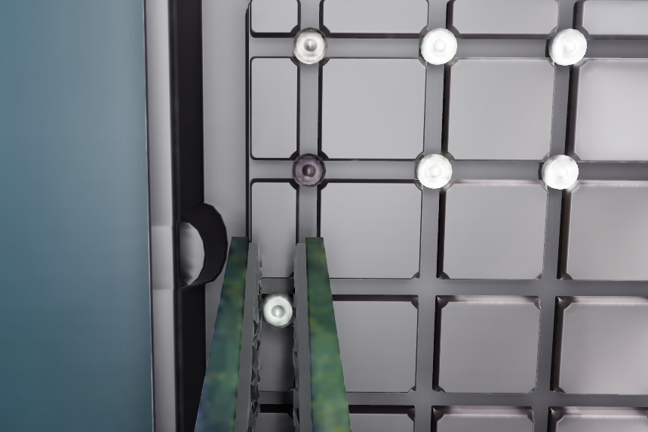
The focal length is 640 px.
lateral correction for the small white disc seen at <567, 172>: right
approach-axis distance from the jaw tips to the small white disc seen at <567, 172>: 23 mm
